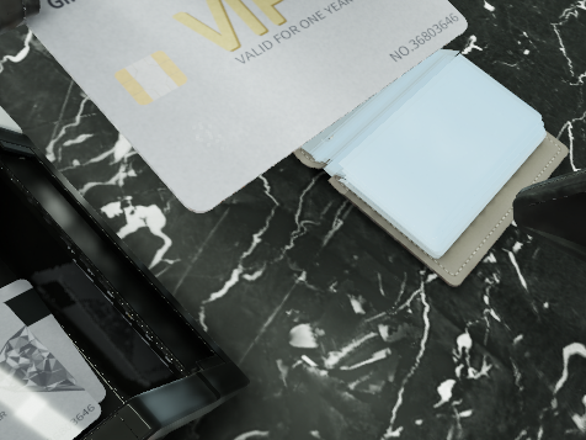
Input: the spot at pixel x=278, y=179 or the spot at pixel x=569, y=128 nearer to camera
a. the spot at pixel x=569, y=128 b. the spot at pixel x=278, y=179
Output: b.
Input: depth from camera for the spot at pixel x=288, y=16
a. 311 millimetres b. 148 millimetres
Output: b.
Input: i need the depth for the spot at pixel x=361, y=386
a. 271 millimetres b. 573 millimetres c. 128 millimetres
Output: a.
